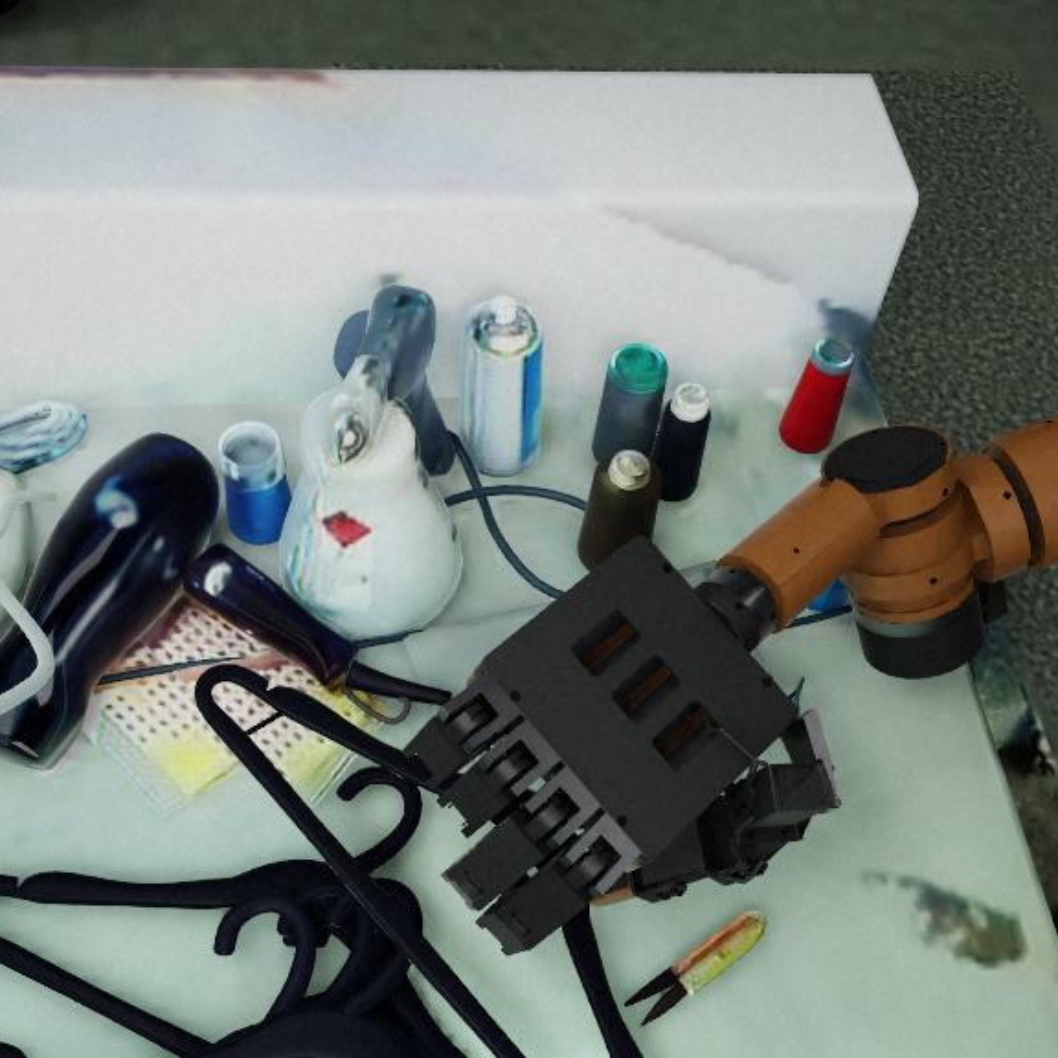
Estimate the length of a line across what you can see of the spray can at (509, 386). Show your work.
Physical span ≈ 5.5 cm
Edge pixels: (461, 385), (541, 387)
Span in the image = √((541 − 461)² + (387 − 385)²) = 80 px
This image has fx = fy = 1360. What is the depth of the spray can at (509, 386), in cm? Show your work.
Depth = focal length × physical span / span in the image = 1360 × 5.5 / 80 = 93.5 cm
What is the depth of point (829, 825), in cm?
85.8
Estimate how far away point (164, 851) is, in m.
0.79
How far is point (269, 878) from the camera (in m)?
0.78
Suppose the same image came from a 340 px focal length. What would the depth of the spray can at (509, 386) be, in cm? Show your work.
Depth = focal length × physical span / span in the image = 340 × 5.5 / 80 = 23.4 cm
